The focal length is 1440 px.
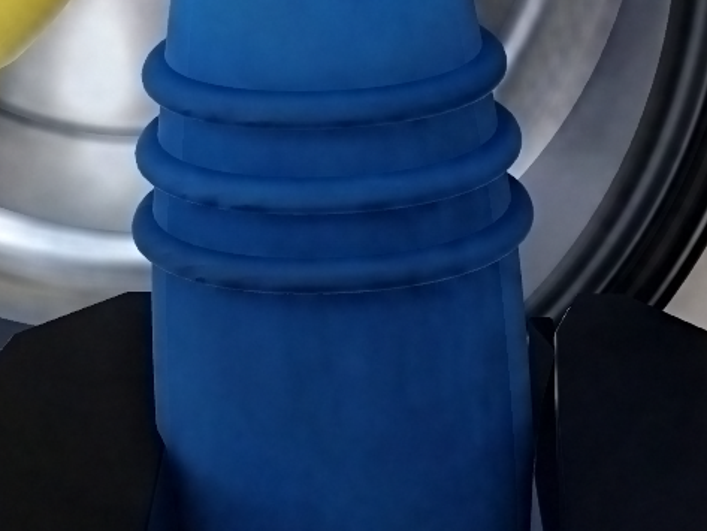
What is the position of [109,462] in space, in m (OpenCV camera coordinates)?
(-0.013, 0.011, 0.078)

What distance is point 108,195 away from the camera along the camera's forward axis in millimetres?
137

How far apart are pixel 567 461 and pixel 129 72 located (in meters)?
0.069

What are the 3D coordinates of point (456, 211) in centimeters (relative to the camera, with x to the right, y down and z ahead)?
(0.5, -0.3, 7.2)

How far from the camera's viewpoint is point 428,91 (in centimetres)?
6.8

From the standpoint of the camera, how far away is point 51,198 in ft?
0.452

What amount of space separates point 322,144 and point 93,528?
23mm

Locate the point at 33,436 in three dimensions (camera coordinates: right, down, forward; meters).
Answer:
(-0.018, 0.009, 0.081)

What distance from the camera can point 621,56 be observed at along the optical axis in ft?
0.365

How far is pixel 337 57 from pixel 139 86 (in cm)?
6.5

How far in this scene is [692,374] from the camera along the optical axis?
0.082 m

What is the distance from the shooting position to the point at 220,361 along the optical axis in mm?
75

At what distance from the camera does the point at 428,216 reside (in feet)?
0.233

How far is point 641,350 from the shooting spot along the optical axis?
8.5cm

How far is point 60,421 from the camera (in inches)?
3.23
